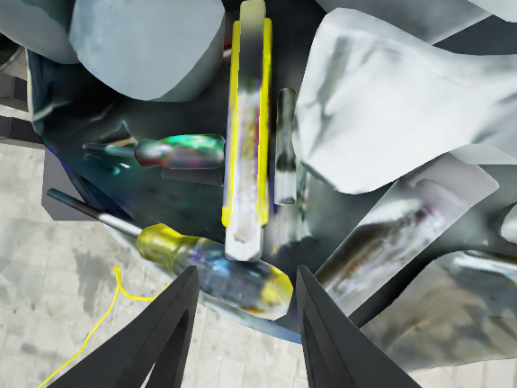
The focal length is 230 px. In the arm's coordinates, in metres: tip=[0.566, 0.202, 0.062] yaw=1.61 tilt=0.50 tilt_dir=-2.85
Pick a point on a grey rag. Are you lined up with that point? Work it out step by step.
Grey rag: pixel (181, 50)
Where the gripper would land: (255, 258)
Gap right in the image ≈ -0.041 m
Gap up in the image ≈ 0.113 m
Image right, in the arm's axes = (cos(yaw), sin(yaw)) = (cos(1.61), sin(1.61)) = (-0.039, 0.999)
Image up, in the arm's axes = (-sin(yaw), cos(yaw)) = (-0.999, -0.039)
Move = gap right × image right + gap up × image up = -0.041 × (-0.039, 0.999) + 0.113 × (-0.999, -0.039) = (-0.111, -0.045) m
New position = tip + move = (0.566, 0.202) + (-0.111, -0.045) = (0.455, 0.157) m
Distance to move = √((-0.111)² + (-0.045)²) = 0.120 m
Lined up (within 0.02 m)? 0.120 ≥ 0.02, so no
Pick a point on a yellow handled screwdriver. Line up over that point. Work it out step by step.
Yellow handled screwdriver: pixel (246, 281)
Where the gripper would land: (255, 258)
Gap right in the image ≈ -0.007 m
Gap up in the image ≈ -0.014 m
Image right, in the arm's axes = (cos(yaw), sin(yaw)) = (cos(1.61), sin(1.61)) = (-0.039, 0.999)
Image up, in the arm's axes = (-sin(yaw), cos(yaw)) = (-0.999, -0.039)
Move = gap right × image right + gap up × image up = -0.007 × (-0.039, 0.999) + (-0.014) × (-0.999, -0.039) = (0.014, -0.006) m
New position = tip + move = (0.566, 0.202) + (0.014, -0.006) = (0.580, 0.196) m
Distance to move = √(0.014² + (-0.006)²) = 0.015 m
Lined up before moving (within 0.02 m)? 0.015 < 0.02, so yes
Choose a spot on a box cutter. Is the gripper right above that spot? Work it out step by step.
Box cutter: pixel (243, 139)
Where the gripper would land: (255, 258)
Gap right in the image ≈ -0.008 m
Gap up in the image ≈ 0.065 m
Image right, in the arm's axes = (cos(yaw), sin(yaw)) = (cos(1.61), sin(1.61)) = (-0.039, 0.999)
Image up, in the arm's axes = (-sin(yaw), cos(yaw)) = (-0.999, -0.039)
Move = gap right × image right + gap up × image up = -0.008 × (-0.039, 0.999) + 0.065 × (-0.999, -0.039) = (-0.065, -0.011) m
New position = tip + move = (0.566, 0.202) + (-0.065, -0.011) = (0.501, 0.191) m
Distance to move = √((-0.065)² + (-0.011)²) = 0.066 m
Lined up (within 0.02 m)? 0.066 ≥ 0.02, so no
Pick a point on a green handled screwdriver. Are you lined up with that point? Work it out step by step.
Green handled screwdriver: pixel (186, 149)
Where the gripper would land: (255, 258)
Gap right in the image ≈ -0.047 m
Gap up in the image ≈ 0.062 m
Image right, in the arm's axes = (cos(yaw), sin(yaw)) = (cos(1.61), sin(1.61)) = (-0.039, 0.999)
Image up, in the arm's axes = (-sin(yaw), cos(yaw)) = (-0.999, -0.039)
Move = gap right × image right + gap up × image up = -0.047 × (-0.039, 0.999) + 0.062 × (-0.999, -0.039) = (-0.060, -0.049) m
New position = tip + move = (0.566, 0.202) + (-0.060, -0.049) = (0.506, 0.153) m
Distance to move = √((-0.060)² + (-0.049)²) = 0.077 m
Lined up (within 0.02 m)? 0.077 ≥ 0.02, so no
